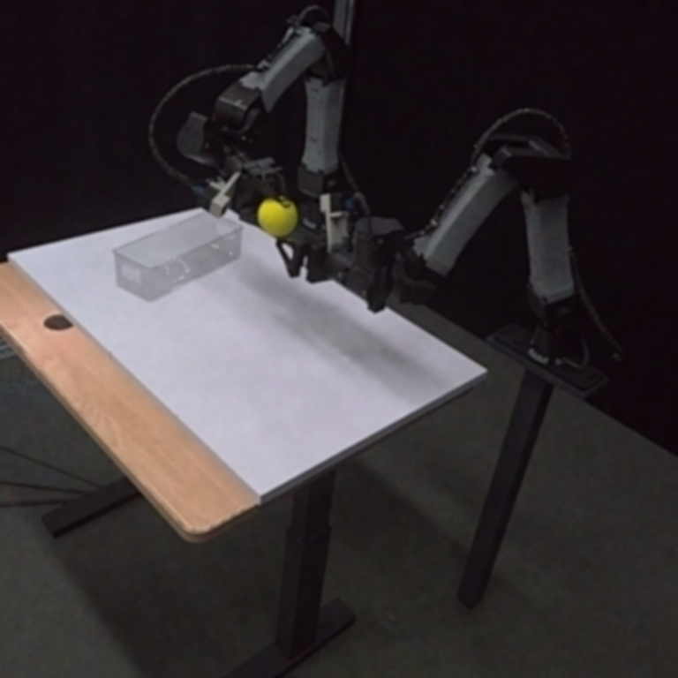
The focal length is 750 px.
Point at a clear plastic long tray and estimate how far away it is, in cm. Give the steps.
Pixel: (185, 244)
Edge pixels: (116, 286), (241, 234)
Apparent size = √((241 - 116)² + (286 - 234)²) = 135 px
Real size ≈ 27.0 cm
Distance = focal length · real size / apparent size = 750 · 27.0 / 135 = 150.0 cm
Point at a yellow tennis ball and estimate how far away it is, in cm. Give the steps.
Pixel: (273, 222)
Edge pixels: (258, 214), (296, 221)
Apparent size = √((296 - 258)² + (221 - 214)²) = 39 px
Real size ≈ 6.5 cm
Distance = focal length · real size / apparent size = 750 · 6.5 / 39 = 125.0 cm
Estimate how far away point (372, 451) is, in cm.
211.5
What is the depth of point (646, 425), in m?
2.282
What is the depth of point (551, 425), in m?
2.301
